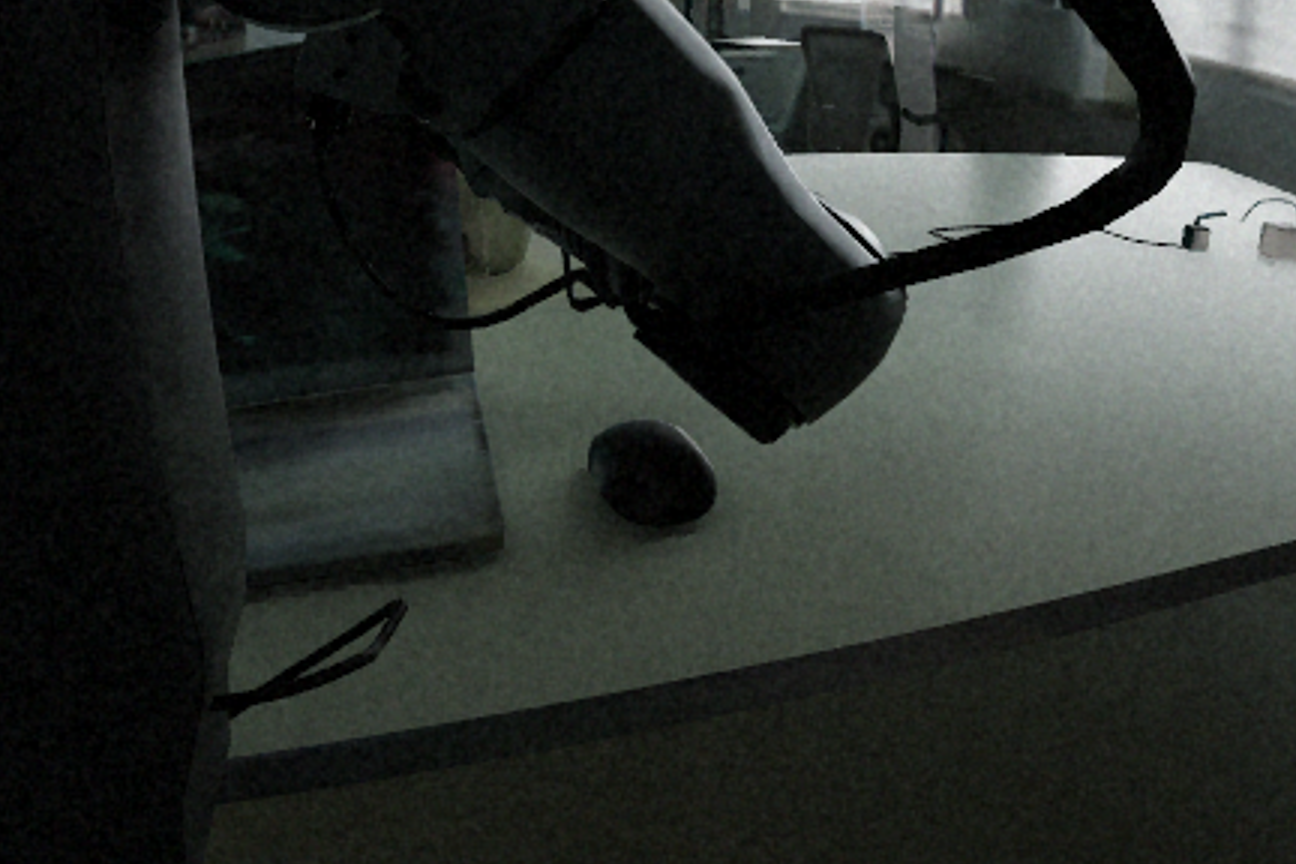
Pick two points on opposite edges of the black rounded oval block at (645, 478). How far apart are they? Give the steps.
Actual span ≈ 5.7 cm
Edges: (615, 510), (686, 438)
Span in pixels = √((686 - 615)² + (510 - 438)²) = 101 px
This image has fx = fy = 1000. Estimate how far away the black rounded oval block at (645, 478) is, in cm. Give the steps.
Distance from the camera = focal length · actual span / span in pixels = 1000 · 5.7 / 101 = 56.4 cm
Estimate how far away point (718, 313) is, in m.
0.26
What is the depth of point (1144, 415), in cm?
65.6
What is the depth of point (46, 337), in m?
0.16
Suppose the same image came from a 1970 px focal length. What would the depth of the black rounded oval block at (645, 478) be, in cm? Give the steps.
Distance from the camera = focal length · actual span / span in pixels = 1970 · 5.7 / 101 = 111.2 cm
